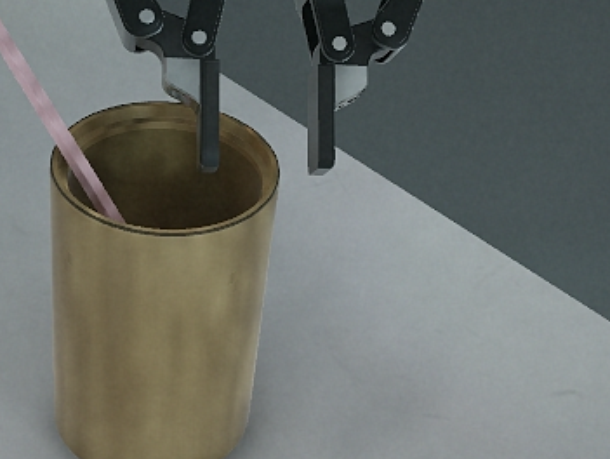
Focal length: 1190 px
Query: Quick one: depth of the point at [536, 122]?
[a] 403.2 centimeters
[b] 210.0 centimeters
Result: b
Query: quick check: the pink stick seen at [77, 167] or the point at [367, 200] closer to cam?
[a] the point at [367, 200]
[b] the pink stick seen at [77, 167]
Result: b
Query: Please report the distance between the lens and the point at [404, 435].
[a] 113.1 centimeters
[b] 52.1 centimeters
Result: b
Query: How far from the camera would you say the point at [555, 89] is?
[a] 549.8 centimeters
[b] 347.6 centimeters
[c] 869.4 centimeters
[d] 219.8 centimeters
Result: d
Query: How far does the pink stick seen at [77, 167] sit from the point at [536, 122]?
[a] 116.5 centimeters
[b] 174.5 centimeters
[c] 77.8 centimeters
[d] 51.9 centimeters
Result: b
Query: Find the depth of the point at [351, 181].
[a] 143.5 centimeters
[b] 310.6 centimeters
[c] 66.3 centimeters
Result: c
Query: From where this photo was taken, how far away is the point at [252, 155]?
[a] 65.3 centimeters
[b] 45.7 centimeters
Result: b
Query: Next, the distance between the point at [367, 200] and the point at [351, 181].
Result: 1.8 centimeters.
